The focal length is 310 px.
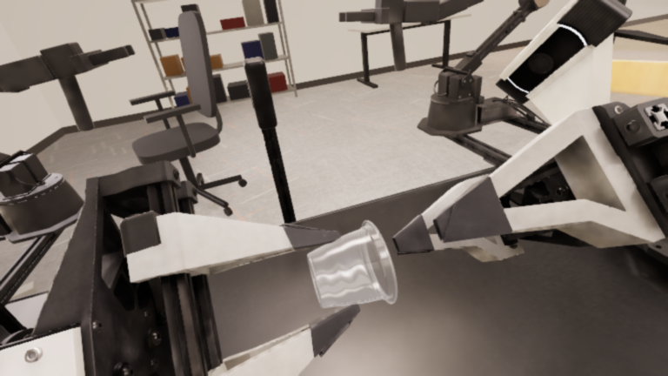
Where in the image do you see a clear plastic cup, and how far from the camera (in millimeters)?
(344,268), 144 millimeters

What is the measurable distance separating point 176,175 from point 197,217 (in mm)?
28

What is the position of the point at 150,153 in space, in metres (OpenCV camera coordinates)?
(-0.998, -0.186, 1.699)

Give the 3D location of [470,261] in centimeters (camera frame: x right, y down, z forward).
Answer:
(17.6, 9.5, 40.4)

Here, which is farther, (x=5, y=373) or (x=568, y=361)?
(x=568, y=361)

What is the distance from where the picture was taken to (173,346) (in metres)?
0.124

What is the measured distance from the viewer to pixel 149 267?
12.2 centimetres

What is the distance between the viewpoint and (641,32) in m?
0.195

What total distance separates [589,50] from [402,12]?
46.3 centimetres

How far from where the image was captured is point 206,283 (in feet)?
0.544

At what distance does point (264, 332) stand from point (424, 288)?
19.3cm

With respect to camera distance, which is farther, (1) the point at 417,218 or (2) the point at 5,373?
(1) the point at 417,218

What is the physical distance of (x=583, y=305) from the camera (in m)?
0.333

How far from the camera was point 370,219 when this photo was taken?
1.664ft

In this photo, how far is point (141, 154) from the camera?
1.704m

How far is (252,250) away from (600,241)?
0.508 ft

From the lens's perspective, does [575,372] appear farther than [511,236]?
Yes

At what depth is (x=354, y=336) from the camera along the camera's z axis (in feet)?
1.094
